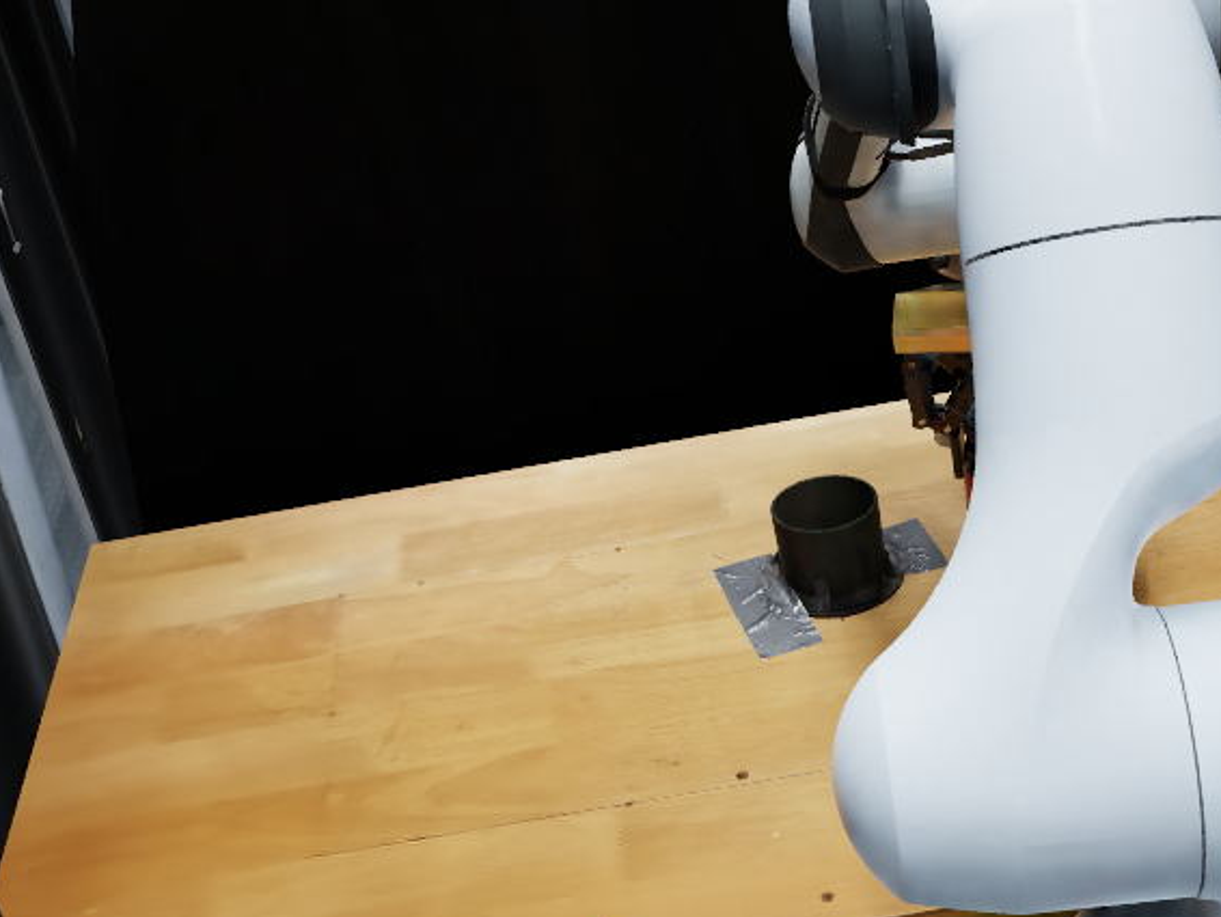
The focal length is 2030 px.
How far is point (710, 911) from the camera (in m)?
1.266
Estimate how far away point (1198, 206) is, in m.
0.733
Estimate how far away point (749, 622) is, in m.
1.510
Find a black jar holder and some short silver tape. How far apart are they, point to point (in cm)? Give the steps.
Black jar holder: pixel (812, 523), depth: about 155.7 cm
Short silver tape: pixel (902, 540), depth: about 156.8 cm
Difference across the image: about 7.2 cm
Depth difference = 156.8 - 155.7 = 1.1 cm
Total distance = sqrt(difference across the image^2 + depth difference^2) = sqrt(7.2^2 + 1.1^2) = 7.3 cm
